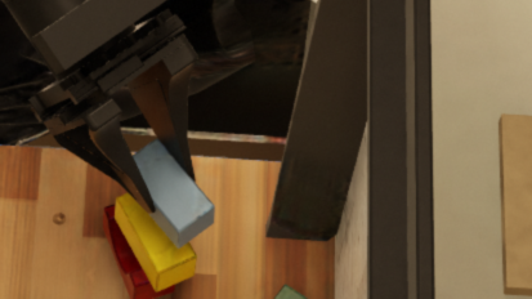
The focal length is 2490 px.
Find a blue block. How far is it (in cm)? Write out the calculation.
Pixel: (178, 208)
Endpoints: (154, 204), (189, 175)
Apparent size = √((189 - 154)² + (204 - 175)²) = 45 px
Actual size ≈ 2.8 cm
Distance from the camera = focal length · actual size / apparent size = 2490 · 2.8 / 45 = 154.9 cm
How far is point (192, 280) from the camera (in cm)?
163.5
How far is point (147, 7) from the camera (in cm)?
141.5
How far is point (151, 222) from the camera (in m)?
1.588
